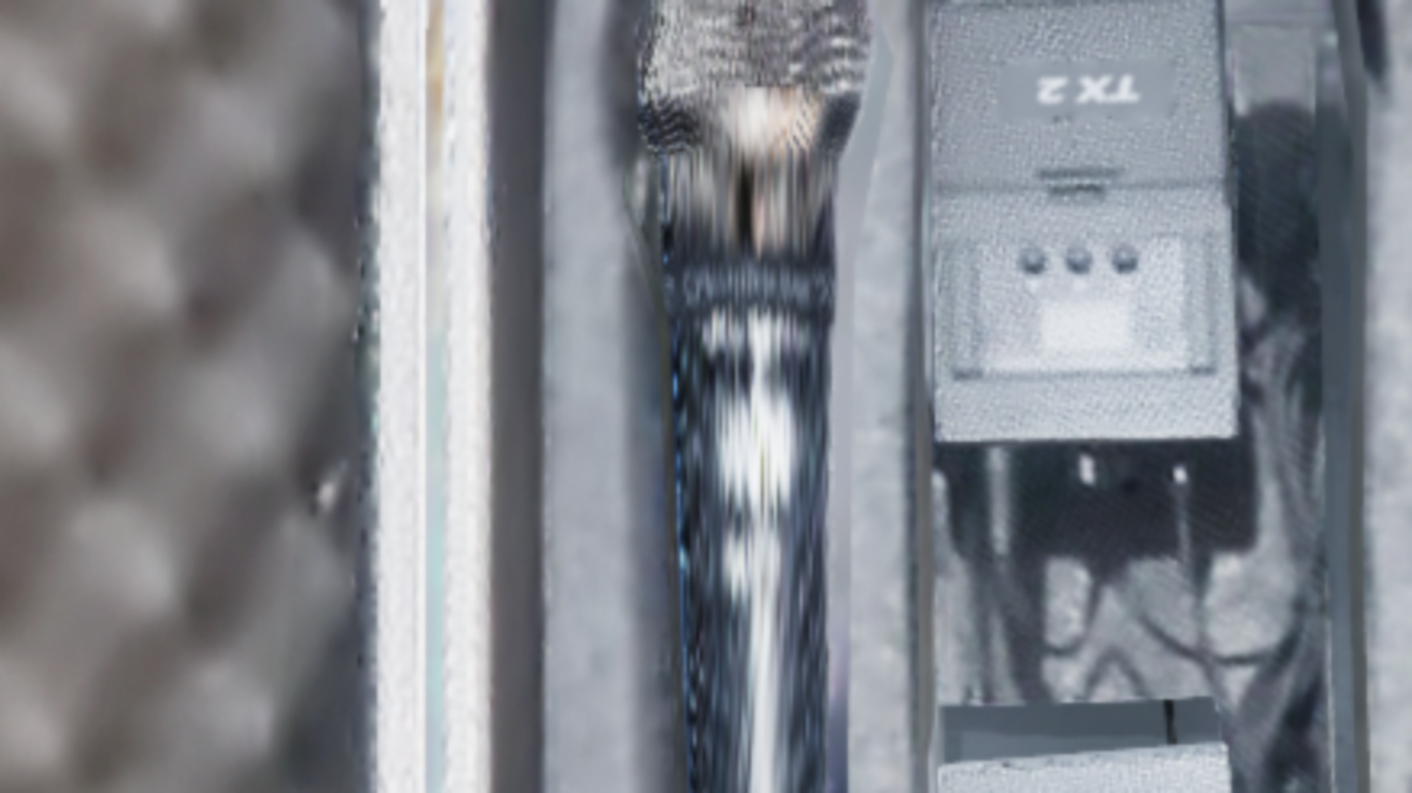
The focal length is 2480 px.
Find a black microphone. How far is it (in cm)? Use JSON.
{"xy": [733, 217], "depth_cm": 49.1}
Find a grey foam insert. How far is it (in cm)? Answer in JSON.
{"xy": [604, 427], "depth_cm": 49.2}
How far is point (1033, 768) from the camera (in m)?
0.48
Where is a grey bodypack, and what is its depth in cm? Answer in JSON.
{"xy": [1094, 101], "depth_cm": 49.6}
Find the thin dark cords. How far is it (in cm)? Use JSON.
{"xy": [1213, 549], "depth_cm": 49.7}
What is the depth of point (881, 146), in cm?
48.8
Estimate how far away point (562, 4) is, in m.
0.50
